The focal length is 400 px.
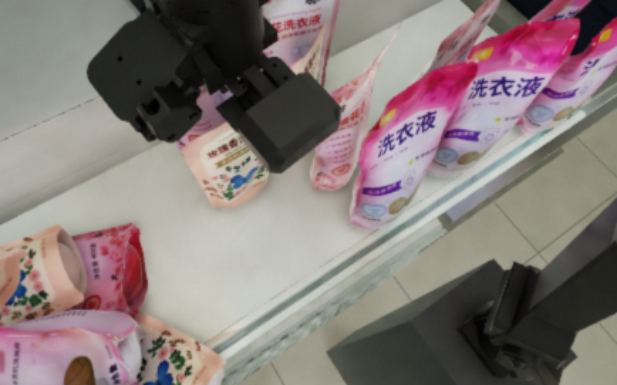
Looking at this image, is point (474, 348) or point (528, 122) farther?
point (528, 122)

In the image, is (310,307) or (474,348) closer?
(474,348)

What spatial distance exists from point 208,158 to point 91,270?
0.21 m

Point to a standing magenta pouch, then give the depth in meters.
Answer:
[421,124], 0.416 meters

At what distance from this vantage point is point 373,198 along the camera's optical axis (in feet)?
1.46

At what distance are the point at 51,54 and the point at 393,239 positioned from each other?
0.42 m

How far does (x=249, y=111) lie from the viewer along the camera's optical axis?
250 mm

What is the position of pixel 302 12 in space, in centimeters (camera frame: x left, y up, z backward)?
(0.7, 20.4, -45.3)

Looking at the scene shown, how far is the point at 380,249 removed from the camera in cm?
51.3

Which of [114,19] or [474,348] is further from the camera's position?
[474,348]

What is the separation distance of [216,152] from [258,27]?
7.58 inches

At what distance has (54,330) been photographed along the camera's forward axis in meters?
0.39

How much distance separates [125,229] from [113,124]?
0.425ft

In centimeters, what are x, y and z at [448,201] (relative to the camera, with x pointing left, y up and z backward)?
(-18.8, -1.1, -54.4)

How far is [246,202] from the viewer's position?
0.53m

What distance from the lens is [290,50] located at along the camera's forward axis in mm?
496

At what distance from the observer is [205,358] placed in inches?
16.99

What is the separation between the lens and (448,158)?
50.7 cm
